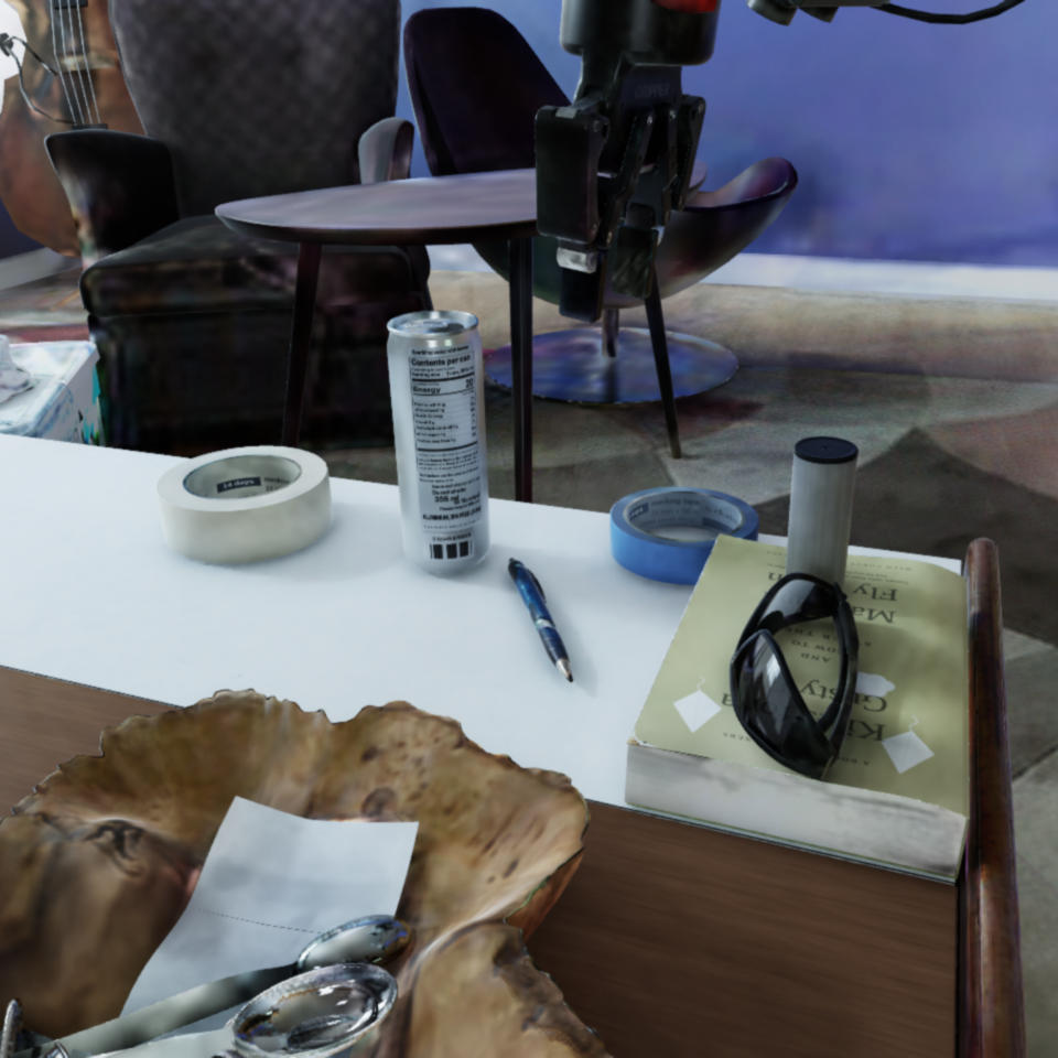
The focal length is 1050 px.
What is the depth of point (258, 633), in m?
0.609
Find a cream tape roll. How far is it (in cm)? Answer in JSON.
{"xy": [270, 498], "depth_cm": 68.7}
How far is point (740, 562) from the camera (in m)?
0.593
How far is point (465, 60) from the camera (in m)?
2.211
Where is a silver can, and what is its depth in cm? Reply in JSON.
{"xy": [433, 349], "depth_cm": 59.9}
